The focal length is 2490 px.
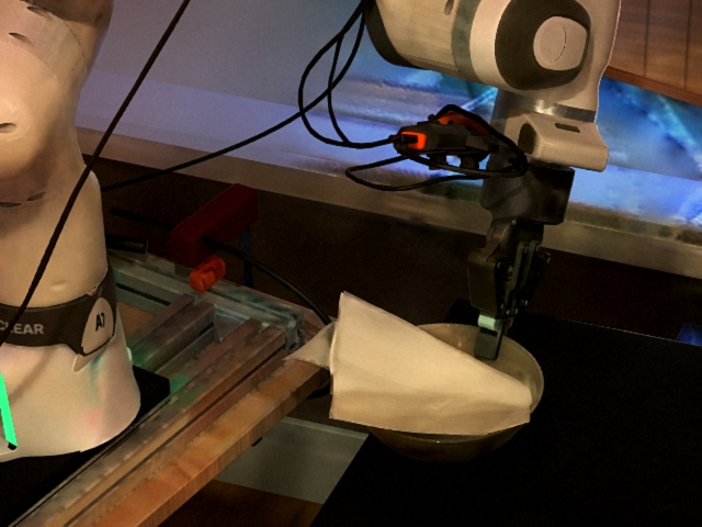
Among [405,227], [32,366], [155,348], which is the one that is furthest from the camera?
[405,227]

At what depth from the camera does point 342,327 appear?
2.13m

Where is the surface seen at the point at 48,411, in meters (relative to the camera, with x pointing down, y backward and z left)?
(0.121, -2.037, 0.247)

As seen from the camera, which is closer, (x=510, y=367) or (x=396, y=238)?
(x=510, y=367)

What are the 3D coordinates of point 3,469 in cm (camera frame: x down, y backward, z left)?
(16.8, -203.9, 28.4)

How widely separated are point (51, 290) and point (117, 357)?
111 millimetres

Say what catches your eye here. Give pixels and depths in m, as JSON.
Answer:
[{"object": "white napkin", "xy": [388, 348], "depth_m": 2.135}]

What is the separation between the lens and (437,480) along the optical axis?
208.3 centimetres

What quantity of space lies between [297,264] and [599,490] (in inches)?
42.66

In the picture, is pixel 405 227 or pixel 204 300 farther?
pixel 405 227

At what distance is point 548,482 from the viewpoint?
2077 millimetres

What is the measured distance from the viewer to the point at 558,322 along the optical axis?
7.469 ft

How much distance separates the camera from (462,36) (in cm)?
201.7

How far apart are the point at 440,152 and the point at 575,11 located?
0.592ft

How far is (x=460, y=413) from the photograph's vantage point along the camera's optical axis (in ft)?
6.84

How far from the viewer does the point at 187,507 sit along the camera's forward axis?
129.09 inches

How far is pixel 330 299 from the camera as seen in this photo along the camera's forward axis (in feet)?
10.19

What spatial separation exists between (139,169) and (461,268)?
16.93 inches
